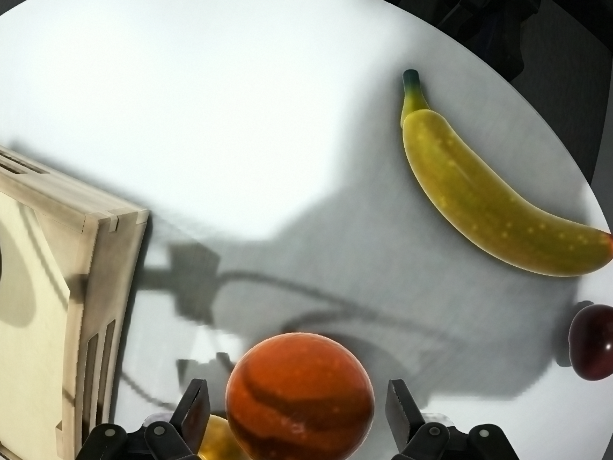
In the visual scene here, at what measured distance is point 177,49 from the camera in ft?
0.53

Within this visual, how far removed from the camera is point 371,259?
0.18 meters

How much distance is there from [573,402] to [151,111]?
0.38 metres

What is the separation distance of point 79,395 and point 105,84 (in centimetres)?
17.5

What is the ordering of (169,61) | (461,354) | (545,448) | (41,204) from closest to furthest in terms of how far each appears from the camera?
1. (41,204)
2. (169,61)
3. (461,354)
4. (545,448)

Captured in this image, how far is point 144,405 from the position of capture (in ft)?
0.63

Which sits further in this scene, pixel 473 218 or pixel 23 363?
pixel 23 363

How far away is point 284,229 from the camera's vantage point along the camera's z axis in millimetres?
178

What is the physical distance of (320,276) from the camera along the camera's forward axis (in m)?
0.18

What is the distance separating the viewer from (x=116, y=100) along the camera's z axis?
164 mm

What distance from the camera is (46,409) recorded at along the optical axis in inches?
7.36

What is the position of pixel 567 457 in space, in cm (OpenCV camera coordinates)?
(26.3, 22.8, 21.8)

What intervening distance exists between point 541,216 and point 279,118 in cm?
14.7

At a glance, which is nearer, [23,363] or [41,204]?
[41,204]

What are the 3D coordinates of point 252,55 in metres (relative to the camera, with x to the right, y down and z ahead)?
(-0.029, -0.093, 0.164)

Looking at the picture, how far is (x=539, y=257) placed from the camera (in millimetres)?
149

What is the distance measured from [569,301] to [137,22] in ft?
1.10
